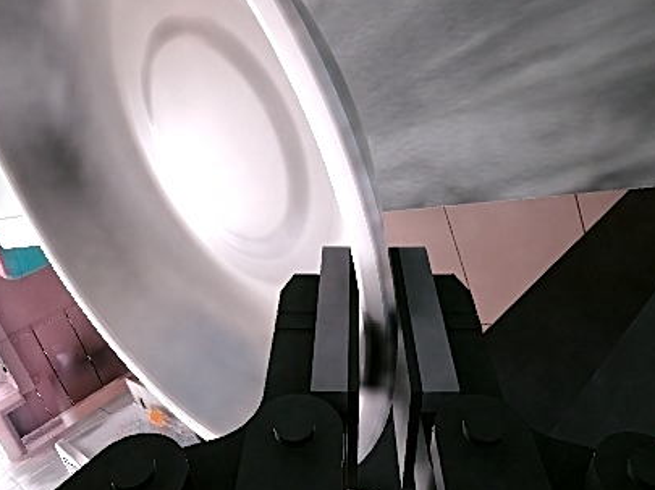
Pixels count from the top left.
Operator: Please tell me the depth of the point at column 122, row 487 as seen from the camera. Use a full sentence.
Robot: The estimated depth of the point at column 122, row 487 from the camera is 6.6 centimeters.
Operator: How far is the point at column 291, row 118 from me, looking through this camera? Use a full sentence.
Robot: The point at column 291, row 118 sits 13.5 centimeters from the camera.
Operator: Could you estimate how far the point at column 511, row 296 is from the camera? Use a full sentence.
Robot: The distance between the lens and the point at column 511, row 296 is 126.0 centimeters.
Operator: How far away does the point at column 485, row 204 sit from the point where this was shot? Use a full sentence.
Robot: Measured from the camera, the point at column 485, row 204 is 120.2 centimeters away.
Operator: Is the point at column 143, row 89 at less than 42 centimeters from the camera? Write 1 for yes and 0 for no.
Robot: 1
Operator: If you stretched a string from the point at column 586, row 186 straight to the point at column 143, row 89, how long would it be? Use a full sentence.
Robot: The straight-line distance between the point at column 586, row 186 and the point at column 143, row 89 is 15.9 centimeters.
